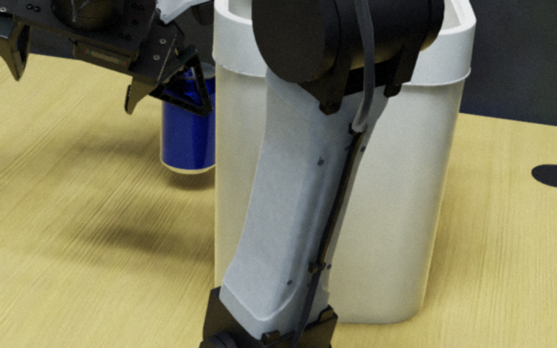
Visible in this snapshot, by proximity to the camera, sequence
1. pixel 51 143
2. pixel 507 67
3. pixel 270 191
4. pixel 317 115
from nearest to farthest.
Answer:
pixel 317 115
pixel 270 191
pixel 51 143
pixel 507 67

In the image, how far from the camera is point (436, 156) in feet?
2.986

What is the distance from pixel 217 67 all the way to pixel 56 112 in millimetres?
520

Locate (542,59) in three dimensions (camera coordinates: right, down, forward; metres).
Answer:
(0.334, -0.146, 1.358)

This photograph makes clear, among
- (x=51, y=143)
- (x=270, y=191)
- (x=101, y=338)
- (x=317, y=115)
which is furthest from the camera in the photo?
(x=51, y=143)

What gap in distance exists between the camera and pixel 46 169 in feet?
4.009

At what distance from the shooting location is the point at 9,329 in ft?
3.113

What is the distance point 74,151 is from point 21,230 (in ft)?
0.615

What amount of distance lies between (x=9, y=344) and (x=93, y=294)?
102 mm

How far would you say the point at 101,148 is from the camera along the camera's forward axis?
4.191 ft

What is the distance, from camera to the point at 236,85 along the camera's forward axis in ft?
2.882

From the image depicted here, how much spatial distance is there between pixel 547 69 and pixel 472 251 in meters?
0.362

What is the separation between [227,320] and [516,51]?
0.755 meters

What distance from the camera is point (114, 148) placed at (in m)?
1.278

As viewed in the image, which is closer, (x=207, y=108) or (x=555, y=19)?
(x=207, y=108)

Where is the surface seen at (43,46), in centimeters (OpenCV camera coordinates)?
(-33.4, -18.2, 152.5)

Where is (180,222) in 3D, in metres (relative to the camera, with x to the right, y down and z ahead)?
(-0.104, 0.052, 1.131)

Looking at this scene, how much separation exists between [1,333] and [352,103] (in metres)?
0.473

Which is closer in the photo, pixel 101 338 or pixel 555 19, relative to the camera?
pixel 101 338

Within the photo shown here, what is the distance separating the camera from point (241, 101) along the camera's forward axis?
88.2cm

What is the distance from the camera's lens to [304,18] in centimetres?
56.6

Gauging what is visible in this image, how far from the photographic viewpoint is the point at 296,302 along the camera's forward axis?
704 millimetres

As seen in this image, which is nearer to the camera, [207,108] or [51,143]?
[207,108]
